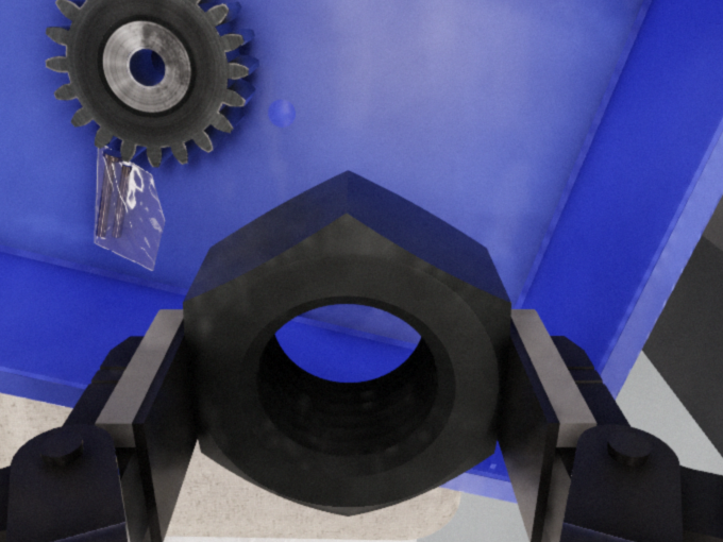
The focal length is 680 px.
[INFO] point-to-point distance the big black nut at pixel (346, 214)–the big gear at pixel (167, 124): 3.4 inches
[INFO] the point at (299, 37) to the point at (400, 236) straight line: 3.9 inches
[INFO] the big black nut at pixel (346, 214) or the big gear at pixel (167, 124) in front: the big black nut
